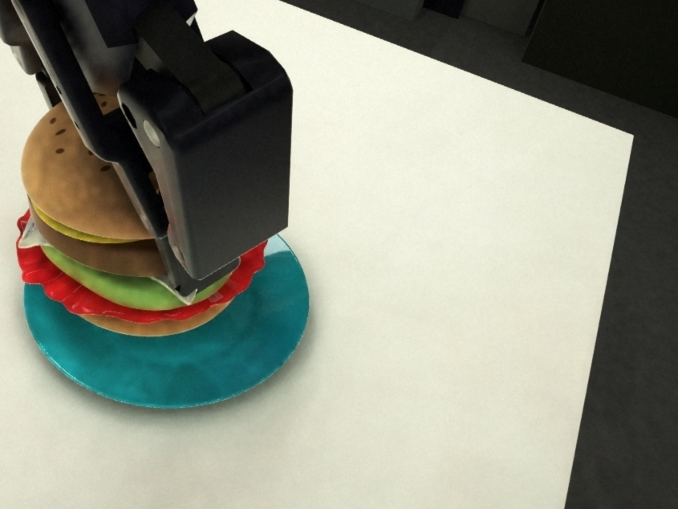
Taking 50 centimeters as the threshold, is the spot at pixel (597, 262) beyond it from the camera? Answer: No
Estimate the camera's range to the spot at pixel (594, 116). Answer: 188.3 centimeters
What's the camera depth reading for the spot at pixel (633, 505)? Answer: 118.8 centimeters
What distance is the spot at pixel (436, 13) from the camera at? Answer: 207.3 centimeters
What's the depth to the spot at pixel (165, 456)? Answer: 25.2 centimeters
Tell me whether the spot at pixel (376, 221) is closer to the camera than the spot at pixel (567, 118). Answer: Yes
